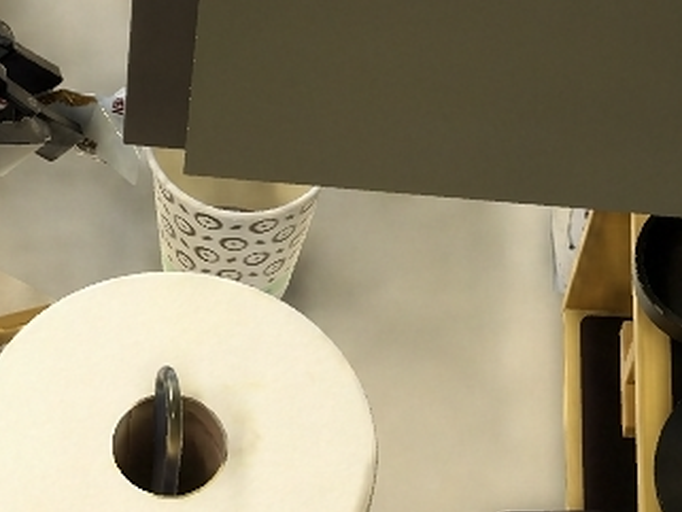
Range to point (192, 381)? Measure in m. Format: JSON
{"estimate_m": 1.30}
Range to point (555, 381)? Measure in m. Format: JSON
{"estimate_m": 1.69}
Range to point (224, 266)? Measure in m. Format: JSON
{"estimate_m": 1.64}
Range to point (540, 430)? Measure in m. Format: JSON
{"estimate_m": 1.67}
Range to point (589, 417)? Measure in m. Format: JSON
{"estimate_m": 1.67}
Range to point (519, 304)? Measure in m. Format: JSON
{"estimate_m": 1.71}
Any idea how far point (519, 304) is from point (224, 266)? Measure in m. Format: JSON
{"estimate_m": 0.16}
